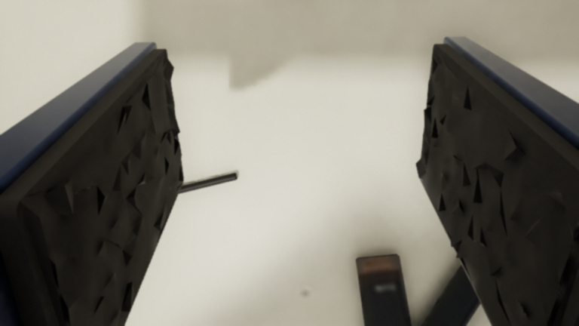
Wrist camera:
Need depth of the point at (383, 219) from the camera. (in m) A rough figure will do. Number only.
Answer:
0.13
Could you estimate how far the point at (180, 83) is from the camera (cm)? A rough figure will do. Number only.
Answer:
13
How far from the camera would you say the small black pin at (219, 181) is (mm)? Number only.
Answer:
130
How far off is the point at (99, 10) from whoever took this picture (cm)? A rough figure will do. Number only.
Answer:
13
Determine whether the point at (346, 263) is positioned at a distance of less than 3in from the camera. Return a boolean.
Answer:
False
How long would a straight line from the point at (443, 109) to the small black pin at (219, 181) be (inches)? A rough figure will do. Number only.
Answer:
3
